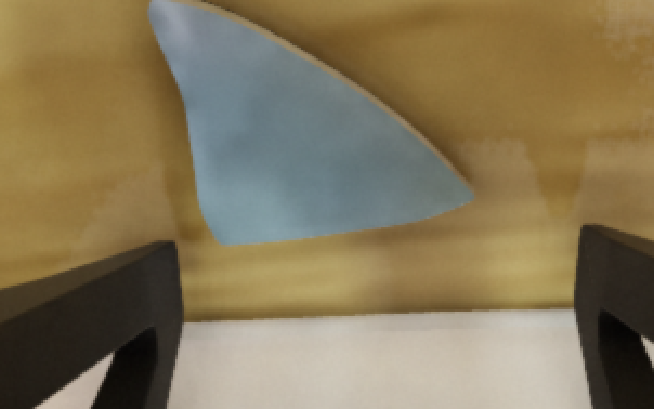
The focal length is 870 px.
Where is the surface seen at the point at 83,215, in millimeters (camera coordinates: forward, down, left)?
(137, 1, 37)

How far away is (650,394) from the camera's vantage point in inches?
4.38

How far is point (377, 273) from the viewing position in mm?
144

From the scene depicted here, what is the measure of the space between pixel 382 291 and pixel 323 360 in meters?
0.015

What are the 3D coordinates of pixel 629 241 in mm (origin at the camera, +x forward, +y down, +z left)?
(107, 5, -38)

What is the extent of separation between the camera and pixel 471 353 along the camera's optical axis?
143 millimetres

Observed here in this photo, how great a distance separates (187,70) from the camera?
115 mm

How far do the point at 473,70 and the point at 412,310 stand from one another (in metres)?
0.049

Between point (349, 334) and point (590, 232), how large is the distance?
0.151 ft

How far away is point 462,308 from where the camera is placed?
14.9cm

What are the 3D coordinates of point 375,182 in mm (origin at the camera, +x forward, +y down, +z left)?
(127, -3, -7)

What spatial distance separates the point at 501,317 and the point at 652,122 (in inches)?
1.68

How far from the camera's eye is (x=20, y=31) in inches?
4.58

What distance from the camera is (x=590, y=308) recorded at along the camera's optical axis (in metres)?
0.122

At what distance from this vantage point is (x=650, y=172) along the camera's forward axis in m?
0.128

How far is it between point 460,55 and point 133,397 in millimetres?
63

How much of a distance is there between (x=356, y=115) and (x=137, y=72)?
0.100 ft

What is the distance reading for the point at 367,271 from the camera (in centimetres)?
14.3
